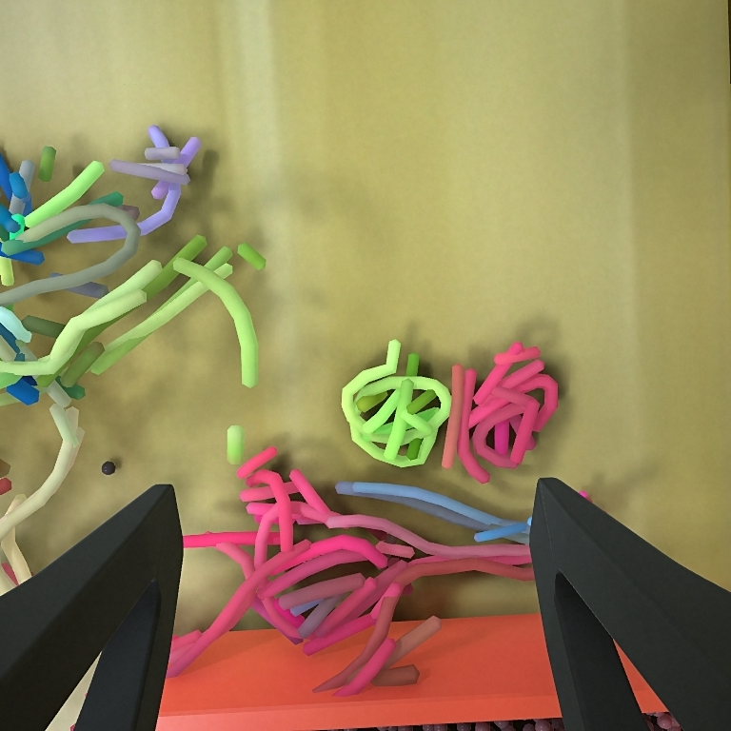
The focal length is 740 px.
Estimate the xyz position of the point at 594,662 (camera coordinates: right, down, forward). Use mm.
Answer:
(31, 41, 101)

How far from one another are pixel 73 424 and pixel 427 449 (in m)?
0.13

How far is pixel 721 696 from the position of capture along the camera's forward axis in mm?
62

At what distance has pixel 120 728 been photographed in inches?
3.76

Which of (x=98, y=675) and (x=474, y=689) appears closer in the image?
(x=98, y=675)

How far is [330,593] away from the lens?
0.26 metres

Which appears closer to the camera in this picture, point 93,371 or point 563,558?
point 563,558

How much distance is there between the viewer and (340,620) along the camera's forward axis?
26.5cm

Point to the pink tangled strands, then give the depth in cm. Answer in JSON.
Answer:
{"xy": [507, 407], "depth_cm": 27.7}

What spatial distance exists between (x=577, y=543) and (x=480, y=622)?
0.21 metres

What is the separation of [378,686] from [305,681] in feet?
0.09

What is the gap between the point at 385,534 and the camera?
0.28 meters

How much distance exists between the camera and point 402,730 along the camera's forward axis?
0.895 ft

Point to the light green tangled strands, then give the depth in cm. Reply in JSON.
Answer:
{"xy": [406, 384], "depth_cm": 27.2}

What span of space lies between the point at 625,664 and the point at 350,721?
0.311 ft

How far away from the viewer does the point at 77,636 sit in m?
0.08

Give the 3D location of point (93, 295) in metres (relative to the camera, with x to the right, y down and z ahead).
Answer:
(-0.091, -0.023, 0.246)

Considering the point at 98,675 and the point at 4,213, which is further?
the point at 4,213

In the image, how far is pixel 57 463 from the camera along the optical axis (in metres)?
0.25
